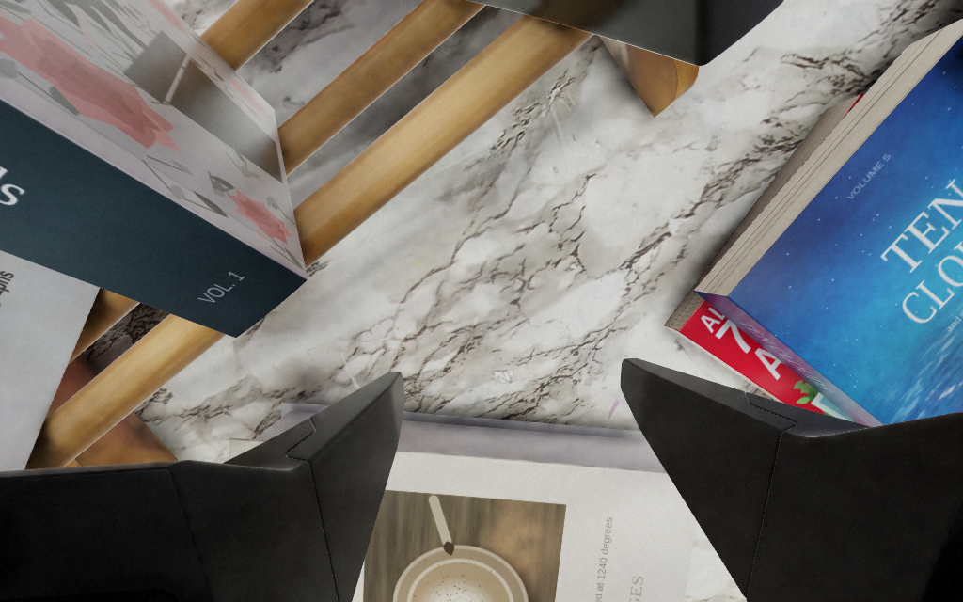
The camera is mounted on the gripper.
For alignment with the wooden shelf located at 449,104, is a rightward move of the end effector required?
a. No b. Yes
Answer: a. No
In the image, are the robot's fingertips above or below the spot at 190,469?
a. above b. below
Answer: a. above
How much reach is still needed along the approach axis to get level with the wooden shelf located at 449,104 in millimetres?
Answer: 6 mm
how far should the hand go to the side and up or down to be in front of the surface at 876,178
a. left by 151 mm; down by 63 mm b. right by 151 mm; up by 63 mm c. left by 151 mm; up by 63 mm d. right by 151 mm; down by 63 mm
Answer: b. right by 151 mm; up by 63 mm
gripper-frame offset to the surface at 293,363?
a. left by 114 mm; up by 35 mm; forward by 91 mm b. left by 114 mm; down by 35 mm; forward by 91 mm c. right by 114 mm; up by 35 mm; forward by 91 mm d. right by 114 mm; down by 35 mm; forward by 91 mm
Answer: b. left by 114 mm; down by 35 mm; forward by 91 mm
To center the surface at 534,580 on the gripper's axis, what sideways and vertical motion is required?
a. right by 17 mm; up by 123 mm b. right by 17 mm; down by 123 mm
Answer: b. right by 17 mm; down by 123 mm
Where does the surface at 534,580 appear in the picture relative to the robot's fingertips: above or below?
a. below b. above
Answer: a. below
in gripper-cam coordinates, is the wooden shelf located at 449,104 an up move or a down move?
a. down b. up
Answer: b. up
